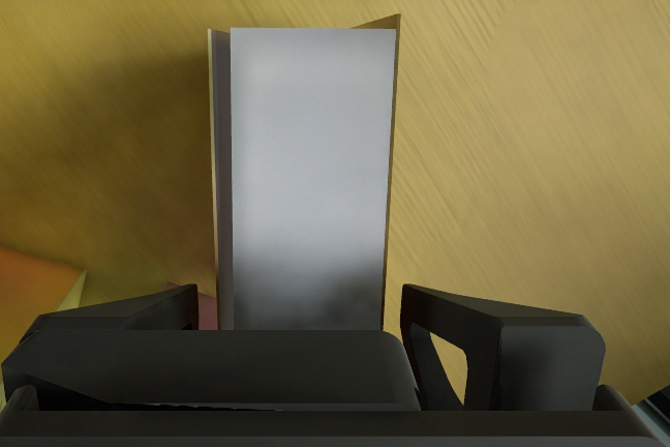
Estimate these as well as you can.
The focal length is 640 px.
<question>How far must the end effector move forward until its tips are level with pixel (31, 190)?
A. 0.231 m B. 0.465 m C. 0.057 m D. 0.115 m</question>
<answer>A</answer>
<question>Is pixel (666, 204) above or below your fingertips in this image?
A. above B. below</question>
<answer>A</answer>
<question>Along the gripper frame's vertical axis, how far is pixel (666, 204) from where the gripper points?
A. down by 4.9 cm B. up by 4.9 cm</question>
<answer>A</answer>
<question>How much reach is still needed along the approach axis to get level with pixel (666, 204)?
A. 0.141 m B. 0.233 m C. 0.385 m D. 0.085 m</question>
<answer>B</answer>
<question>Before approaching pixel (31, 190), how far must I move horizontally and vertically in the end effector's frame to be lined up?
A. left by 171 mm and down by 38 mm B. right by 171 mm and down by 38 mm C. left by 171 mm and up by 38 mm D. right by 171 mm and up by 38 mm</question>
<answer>A</answer>
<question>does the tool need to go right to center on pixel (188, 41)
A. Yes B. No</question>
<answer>B</answer>
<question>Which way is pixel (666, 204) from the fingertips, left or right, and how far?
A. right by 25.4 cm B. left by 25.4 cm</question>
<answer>A</answer>
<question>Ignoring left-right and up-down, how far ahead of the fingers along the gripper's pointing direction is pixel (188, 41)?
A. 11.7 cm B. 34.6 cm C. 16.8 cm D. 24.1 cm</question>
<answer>D</answer>
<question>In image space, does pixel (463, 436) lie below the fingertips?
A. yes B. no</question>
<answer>A</answer>
